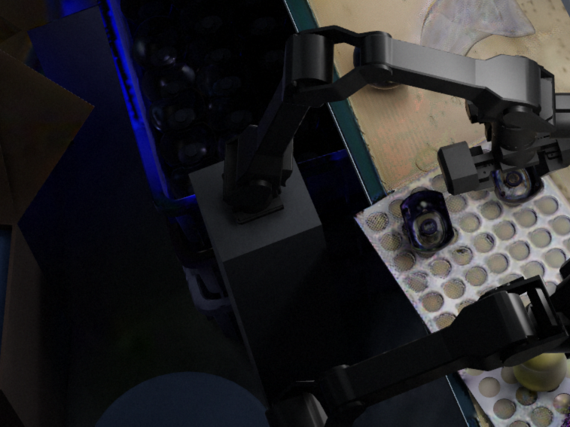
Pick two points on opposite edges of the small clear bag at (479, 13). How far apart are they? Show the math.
Physical size ≈ 13.9 cm
Endpoints: (421, 33), (517, 2)
Size in pixels = √((517 − 421)² + (33 − 2)²) = 101 px
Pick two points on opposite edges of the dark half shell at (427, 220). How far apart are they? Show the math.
Physical size ≈ 6.0 cm
Endpoints: (405, 227), (449, 215)
Size in pixels = √((449 − 405)² + (227 − 215)²) = 46 px
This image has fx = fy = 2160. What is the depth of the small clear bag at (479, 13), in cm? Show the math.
Depth = focal length × physical size / size in pixels = 2160 × 13.9 / 101 = 297.3 cm
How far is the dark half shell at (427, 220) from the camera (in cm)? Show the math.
Depth = focal length × physical size / size in pixels = 2160 × 6.0 / 46 = 281.7 cm
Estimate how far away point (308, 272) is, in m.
2.961
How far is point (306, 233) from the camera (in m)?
2.853
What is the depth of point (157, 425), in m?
3.061
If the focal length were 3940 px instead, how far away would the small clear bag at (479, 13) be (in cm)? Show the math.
Depth = focal length × physical size / size in pixels = 3940 × 13.9 / 101 = 542.2 cm
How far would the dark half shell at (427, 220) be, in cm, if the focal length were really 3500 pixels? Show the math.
Depth = focal length × physical size / size in pixels = 3500 × 6.0 / 46 = 456.5 cm
